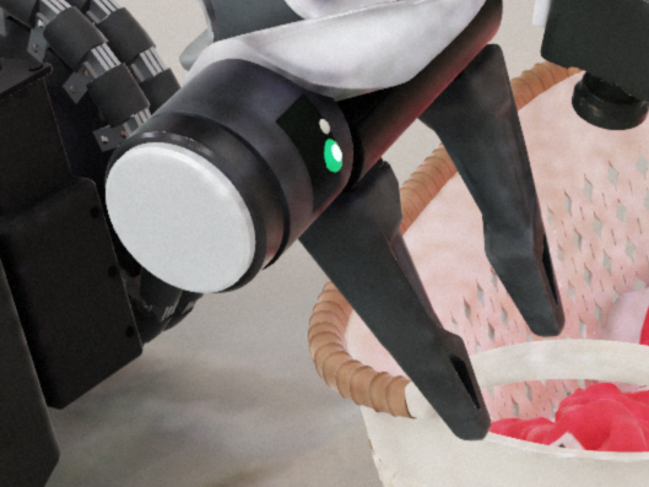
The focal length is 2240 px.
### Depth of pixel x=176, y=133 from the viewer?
48.0 centimeters.

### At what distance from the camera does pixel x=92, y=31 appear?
96.1 centimeters.

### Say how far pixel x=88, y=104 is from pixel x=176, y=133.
50.0 centimeters.

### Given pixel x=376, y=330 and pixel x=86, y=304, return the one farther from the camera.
Pixel x=86, y=304.

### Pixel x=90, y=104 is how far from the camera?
97.3 centimeters.

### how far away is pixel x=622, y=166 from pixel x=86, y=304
24.0 centimeters.

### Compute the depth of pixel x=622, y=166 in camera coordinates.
88.8 centimeters.

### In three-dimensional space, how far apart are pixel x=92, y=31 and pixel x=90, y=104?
3.3 centimeters.

